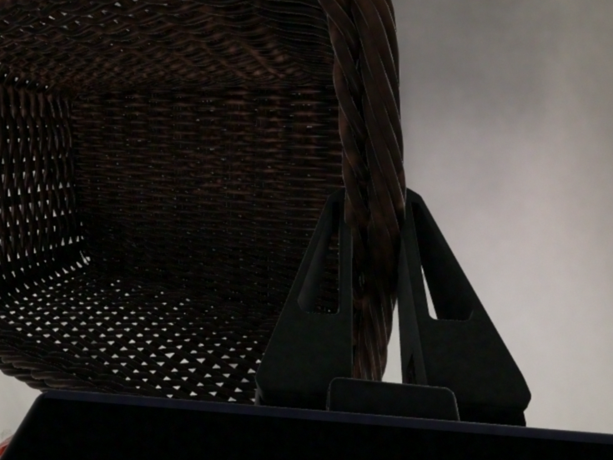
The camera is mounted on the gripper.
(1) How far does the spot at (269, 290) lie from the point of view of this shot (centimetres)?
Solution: 23 cm.
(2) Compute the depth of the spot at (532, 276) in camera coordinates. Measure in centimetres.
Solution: 18 cm.
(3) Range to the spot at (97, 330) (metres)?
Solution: 0.22 m.
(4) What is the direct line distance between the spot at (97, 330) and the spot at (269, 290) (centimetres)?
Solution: 10 cm.
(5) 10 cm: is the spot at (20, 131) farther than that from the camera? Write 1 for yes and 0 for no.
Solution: 1
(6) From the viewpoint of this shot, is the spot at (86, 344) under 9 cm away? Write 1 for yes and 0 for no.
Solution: 0
